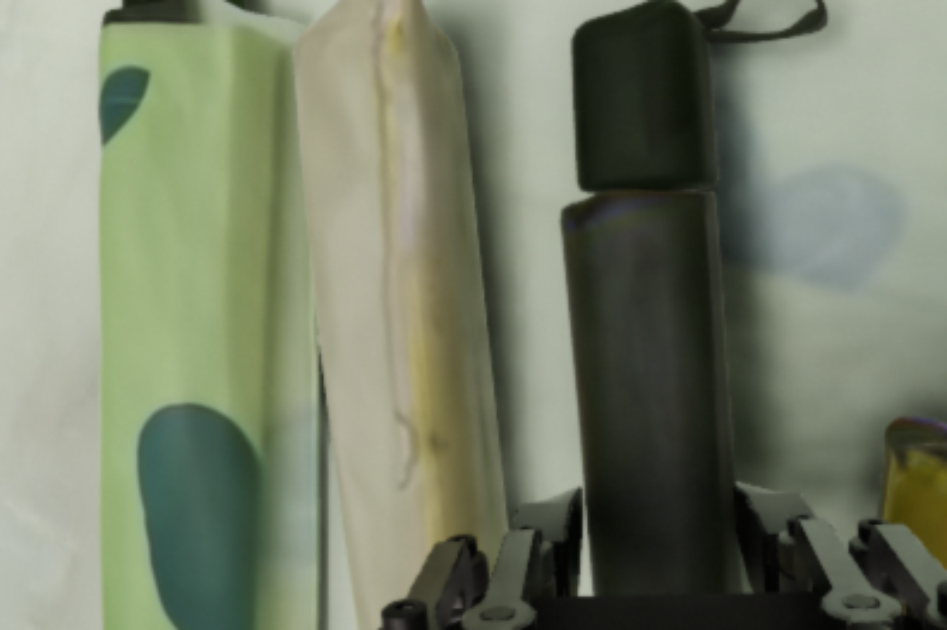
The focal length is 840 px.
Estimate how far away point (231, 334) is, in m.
0.269
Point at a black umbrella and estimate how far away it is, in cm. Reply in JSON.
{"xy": [648, 540], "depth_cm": 20.8}
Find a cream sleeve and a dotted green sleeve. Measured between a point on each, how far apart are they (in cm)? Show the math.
Cream sleeve: pixel (415, 406), depth: about 23.2 cm
Dotted green sleeve: pixel (195, 422), depth: about 27.0 cm
Gap across the image: about 7.9 cm
Depth gap = 27.0 - 23.2 = 3.8 cm
Distance = sqrt(gap across the image^2 + depth gap^2) = sqrt(7.9^2 + 3.8^2) = 8.8 cm
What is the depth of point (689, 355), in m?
0.204
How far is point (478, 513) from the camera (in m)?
0.248
